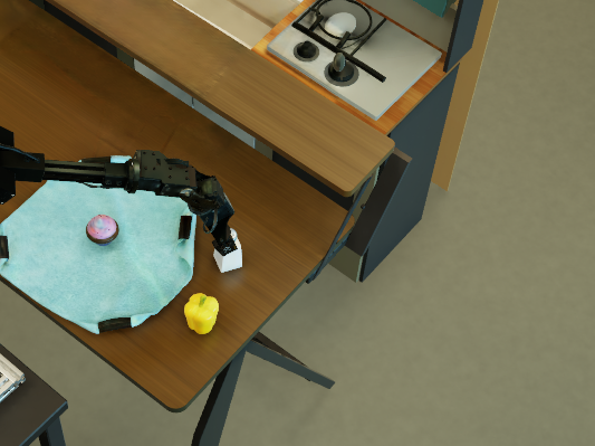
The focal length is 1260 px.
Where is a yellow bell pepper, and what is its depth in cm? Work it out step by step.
Pixel: (197, 307)
Endpoints: (184, 307), (215, 319)
Apparent size = √((215 − 184)² + (319 − 307)²) = 33 px
Physical size ≈ 4.8 cm
Distance = focal length × physical size ÷ apparent size = 1260 × 4.8 ÷ 33 = 183.3 cm
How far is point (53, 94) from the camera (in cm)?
211.5
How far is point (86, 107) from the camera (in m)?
2.100
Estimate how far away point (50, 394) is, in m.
1.777
